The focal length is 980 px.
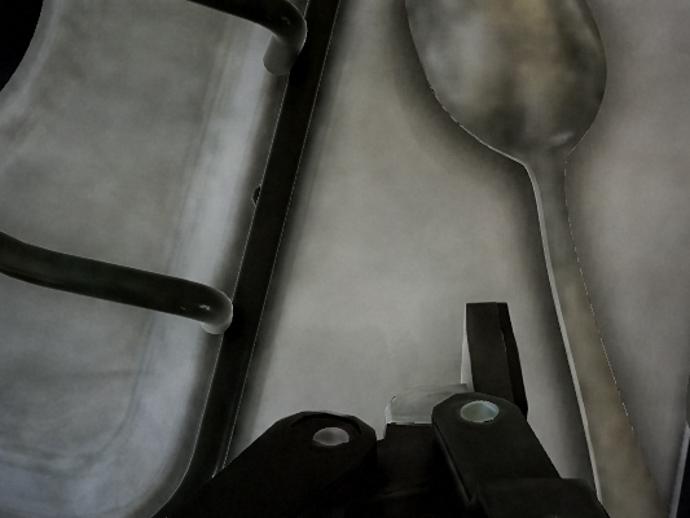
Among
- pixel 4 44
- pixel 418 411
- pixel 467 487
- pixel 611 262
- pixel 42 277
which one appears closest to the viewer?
pixel 467 487

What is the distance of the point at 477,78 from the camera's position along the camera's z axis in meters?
0.201

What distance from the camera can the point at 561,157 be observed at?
0.677ft

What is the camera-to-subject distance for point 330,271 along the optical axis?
0.689 ft

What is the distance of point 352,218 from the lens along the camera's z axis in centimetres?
21.2

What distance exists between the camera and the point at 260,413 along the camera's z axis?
0.670 ft

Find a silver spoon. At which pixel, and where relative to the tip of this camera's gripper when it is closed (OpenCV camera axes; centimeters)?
(530,77), offset (-0.5, -5.5, 3.3)

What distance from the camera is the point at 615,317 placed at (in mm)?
220

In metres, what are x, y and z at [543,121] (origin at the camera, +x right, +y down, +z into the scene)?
(0.041, -0.029, 0.202)

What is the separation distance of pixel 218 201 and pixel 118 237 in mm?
25

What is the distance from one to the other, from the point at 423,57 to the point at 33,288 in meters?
0.101

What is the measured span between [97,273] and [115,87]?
0.237 ft

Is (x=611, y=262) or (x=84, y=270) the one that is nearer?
(x=84, y=270)

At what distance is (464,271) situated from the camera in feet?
0.705

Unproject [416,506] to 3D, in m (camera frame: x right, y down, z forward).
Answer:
(0.009, 0.030, 0.117)

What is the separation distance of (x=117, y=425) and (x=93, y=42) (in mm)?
89

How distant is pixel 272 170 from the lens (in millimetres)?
208
